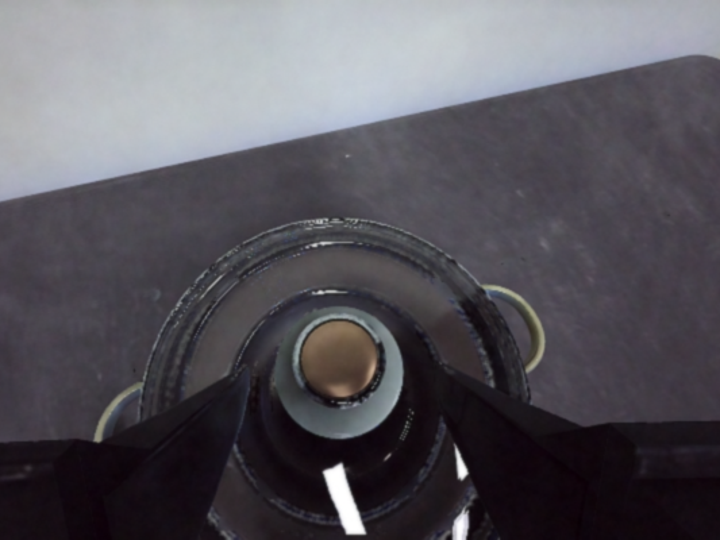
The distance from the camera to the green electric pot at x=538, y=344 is 23.9 centimetres.
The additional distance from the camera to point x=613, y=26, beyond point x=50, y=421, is 21.8 centimetres.
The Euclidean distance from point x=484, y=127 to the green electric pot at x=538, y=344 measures 39.4 centimetres.
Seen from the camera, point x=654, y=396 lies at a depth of 35.0 centimetres.
